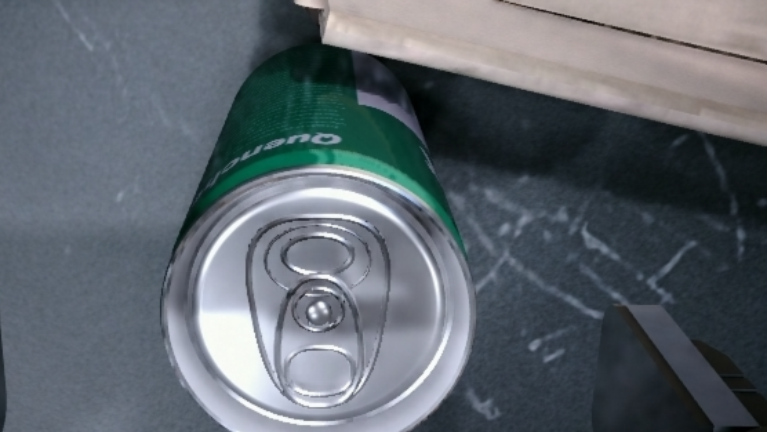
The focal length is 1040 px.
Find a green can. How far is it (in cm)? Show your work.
Pixel: (262, 307)
Edges: (193, 201), (477, 318)
Span in pixels = sqrt((477 - 193)^2 + (318 - 201)^2) = 307 px
Actual span ≈ 5.0 cm
Distance from the camera = focal length * actual span / span in pixels = 1040 * 5.0 / 307 = 16.9 cm
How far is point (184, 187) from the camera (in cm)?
29.8
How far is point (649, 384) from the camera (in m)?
0.127
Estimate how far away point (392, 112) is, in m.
0.217
